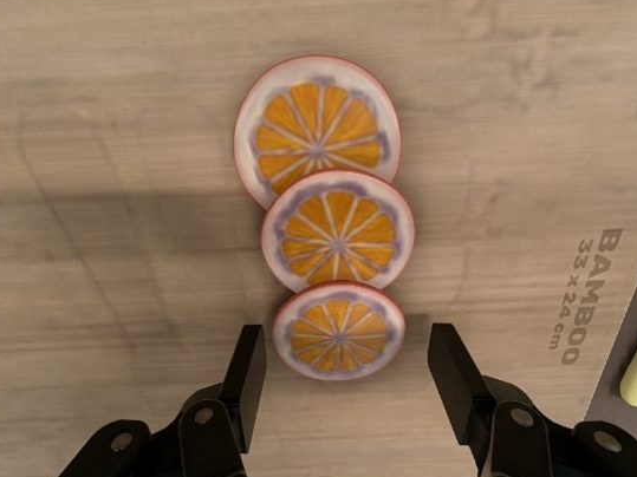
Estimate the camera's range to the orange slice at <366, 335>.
Approximately 12.7 centimeters
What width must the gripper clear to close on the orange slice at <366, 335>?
Approximately 5.5 centimeters
